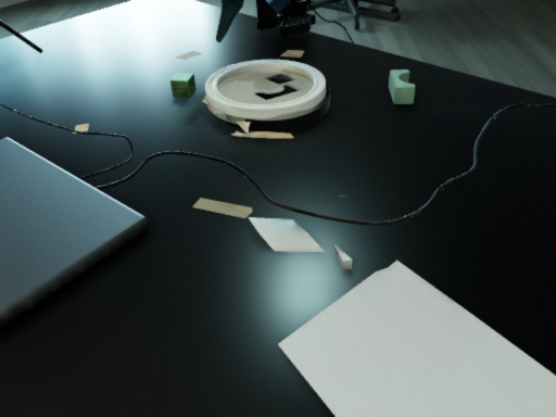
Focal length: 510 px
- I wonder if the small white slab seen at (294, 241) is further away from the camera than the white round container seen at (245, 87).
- no
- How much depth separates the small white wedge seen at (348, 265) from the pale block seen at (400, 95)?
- 10.0 in
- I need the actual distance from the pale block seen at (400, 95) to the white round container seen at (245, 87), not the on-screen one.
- 8.9 in
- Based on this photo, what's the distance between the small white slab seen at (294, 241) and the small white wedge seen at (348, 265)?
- 2.4 in
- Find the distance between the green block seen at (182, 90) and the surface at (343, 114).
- 9.8 in
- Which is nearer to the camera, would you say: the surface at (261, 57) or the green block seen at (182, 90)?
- the green block seen at (182, 90)
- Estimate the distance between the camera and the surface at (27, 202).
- 22.0 in
